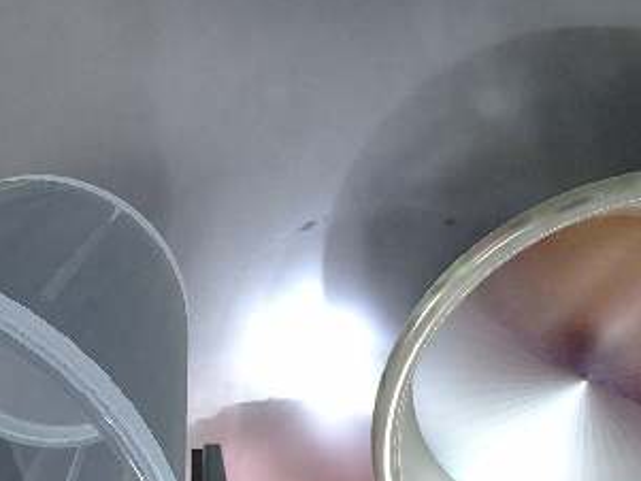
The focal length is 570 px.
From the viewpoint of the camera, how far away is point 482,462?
33.7cm

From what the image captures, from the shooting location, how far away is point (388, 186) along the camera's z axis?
31.8 cm

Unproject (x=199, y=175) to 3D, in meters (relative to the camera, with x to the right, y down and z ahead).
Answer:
(-0.069, -0.036, 0.303)

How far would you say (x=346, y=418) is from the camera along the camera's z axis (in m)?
0.354

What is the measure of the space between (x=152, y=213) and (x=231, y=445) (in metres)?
0.152

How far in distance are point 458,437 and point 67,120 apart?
0.270 metres

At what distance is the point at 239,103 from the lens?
0.970 feet

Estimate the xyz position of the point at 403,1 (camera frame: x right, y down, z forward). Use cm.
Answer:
(3.7, -12.0, 29.3)

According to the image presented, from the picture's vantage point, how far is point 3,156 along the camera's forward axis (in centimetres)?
28.5

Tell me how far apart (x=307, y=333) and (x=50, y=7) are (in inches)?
8.95

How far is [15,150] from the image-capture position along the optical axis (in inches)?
11.23

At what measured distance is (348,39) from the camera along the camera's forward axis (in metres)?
0.294

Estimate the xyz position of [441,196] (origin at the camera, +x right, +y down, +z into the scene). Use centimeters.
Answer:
(5.8, -2.5, 32.4)

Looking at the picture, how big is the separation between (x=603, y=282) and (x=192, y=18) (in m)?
0.241

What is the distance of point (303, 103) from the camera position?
0.985ft

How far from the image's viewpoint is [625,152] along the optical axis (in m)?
0.329
